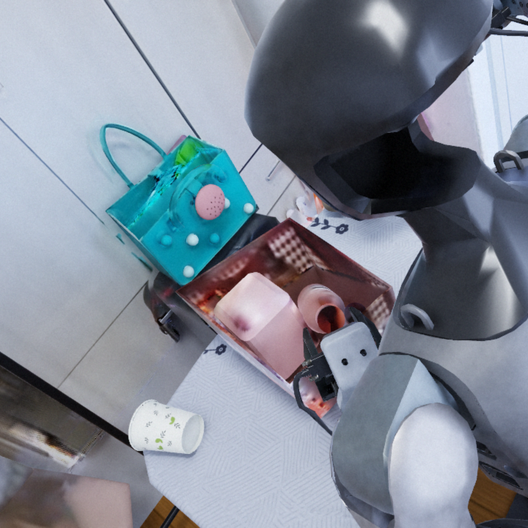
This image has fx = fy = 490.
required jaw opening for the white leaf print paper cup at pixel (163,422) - 6 centimeters.
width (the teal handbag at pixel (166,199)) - 38 centimeters.
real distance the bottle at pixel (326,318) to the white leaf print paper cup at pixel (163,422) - 28 centimeters.
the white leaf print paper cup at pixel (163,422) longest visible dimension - 10 centimeters.
